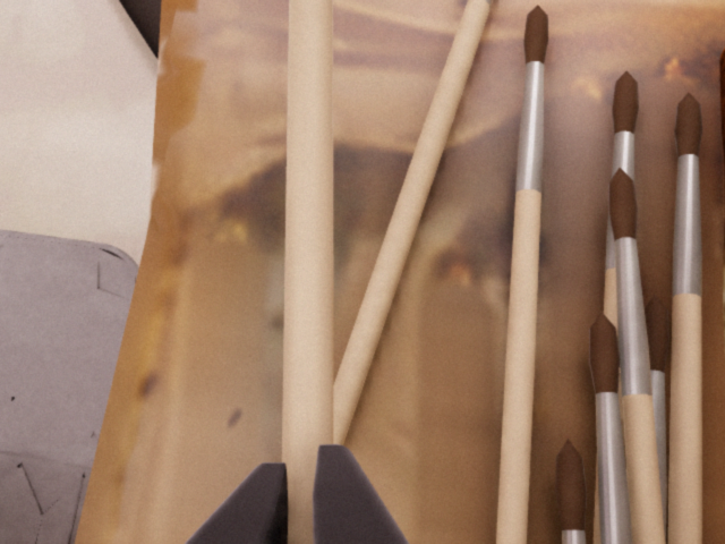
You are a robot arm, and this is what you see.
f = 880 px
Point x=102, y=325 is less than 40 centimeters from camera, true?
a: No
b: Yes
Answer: a
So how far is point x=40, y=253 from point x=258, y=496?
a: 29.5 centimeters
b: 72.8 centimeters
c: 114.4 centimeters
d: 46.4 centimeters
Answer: b
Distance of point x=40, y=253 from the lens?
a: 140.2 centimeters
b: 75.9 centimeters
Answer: b
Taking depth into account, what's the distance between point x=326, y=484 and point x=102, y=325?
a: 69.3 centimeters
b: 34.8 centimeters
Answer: a
